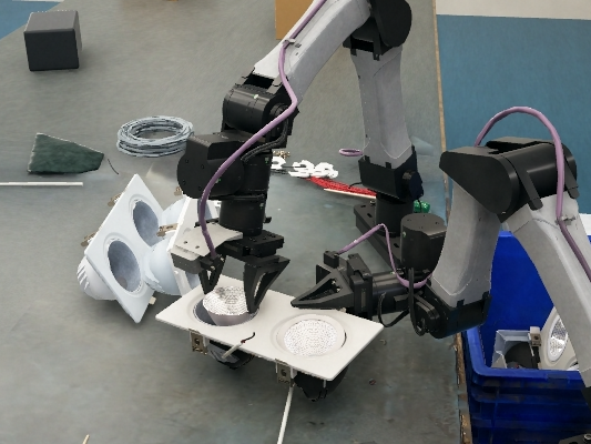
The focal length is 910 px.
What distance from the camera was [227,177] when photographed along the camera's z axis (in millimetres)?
1074

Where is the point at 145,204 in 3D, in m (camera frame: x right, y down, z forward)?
(-0.246, -0.028, 1.494)

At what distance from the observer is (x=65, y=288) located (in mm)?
1426

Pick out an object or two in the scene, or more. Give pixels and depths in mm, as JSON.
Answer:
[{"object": "dark green rag", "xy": [41, 154], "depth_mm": 1853}, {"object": "black box", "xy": [48, 51], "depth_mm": 2366}]

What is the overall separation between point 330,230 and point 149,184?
39.7 cm

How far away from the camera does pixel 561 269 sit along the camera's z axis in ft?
3.072

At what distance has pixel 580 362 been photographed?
93.5cm

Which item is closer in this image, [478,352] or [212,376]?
[212,376]

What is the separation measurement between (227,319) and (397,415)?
24.7 centimetres

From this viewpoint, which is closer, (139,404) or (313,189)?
(139,404)

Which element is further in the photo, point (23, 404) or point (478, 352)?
point (478, 352)

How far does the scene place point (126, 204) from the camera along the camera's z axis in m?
1.430

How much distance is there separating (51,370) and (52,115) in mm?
998

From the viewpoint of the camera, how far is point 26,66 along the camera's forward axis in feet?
7.990

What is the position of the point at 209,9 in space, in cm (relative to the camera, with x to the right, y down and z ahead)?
(-28.0, -68.8, 293.8)

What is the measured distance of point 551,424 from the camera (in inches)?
51.72

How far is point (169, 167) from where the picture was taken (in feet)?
6.017

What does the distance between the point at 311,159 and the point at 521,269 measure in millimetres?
484
